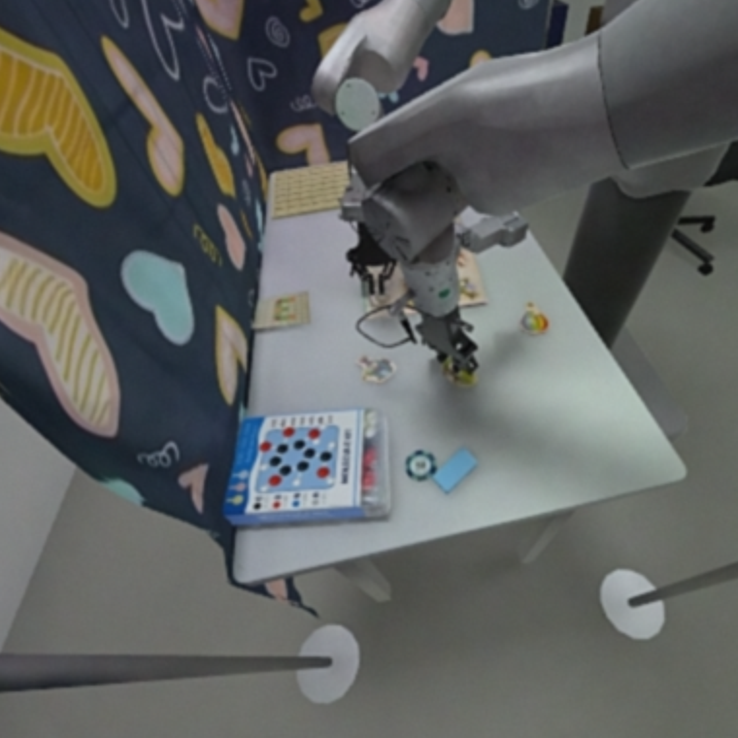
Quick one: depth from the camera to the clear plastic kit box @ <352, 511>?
Approximately 441mm
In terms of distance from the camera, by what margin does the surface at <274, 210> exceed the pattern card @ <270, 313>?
Approximately 217mm
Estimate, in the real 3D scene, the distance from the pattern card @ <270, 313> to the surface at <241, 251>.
Approximately 113mm
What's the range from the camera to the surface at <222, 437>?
Approximately 471mm
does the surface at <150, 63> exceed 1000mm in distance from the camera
Nope
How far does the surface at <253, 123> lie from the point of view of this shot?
Approximately 979mm
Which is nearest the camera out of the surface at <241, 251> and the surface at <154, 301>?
The surface at <154, 301>
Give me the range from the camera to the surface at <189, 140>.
Approximately 534mm
